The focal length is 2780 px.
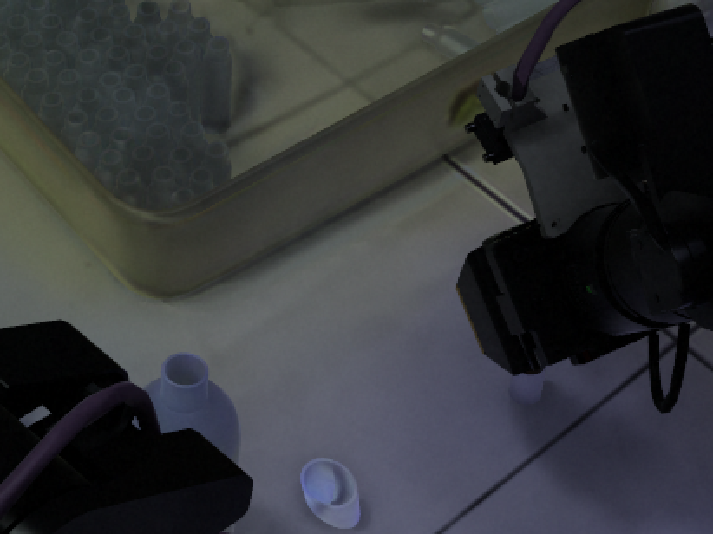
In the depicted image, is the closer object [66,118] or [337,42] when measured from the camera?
[66,118]

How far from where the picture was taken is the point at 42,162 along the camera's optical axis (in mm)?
1395

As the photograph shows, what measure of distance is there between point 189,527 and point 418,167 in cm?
55.8

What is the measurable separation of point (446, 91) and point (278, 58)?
0.422ft

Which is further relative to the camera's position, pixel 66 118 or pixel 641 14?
pixel 641 14

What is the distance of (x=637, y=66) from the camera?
1.111 m

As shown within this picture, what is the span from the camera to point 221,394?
3.993 feet

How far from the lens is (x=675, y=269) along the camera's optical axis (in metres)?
1.061

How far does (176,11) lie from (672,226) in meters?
0.435

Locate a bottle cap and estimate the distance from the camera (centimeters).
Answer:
(335, 488), 132.4 centimeters

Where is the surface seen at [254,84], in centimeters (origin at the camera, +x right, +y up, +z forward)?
(-5.5, 9.8, 148.7)

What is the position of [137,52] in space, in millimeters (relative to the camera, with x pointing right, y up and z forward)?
(-112, 110, 1421)

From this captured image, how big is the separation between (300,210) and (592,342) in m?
0.229

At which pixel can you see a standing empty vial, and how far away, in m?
(210, 99), 1.437 m

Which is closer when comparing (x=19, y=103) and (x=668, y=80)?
(x=668, y=80)

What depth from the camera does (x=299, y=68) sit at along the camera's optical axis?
149.6cm

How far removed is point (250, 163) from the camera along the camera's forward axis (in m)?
1.451

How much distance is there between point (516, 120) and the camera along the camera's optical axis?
3.999 feet

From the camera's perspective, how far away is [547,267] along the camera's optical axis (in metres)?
1.227
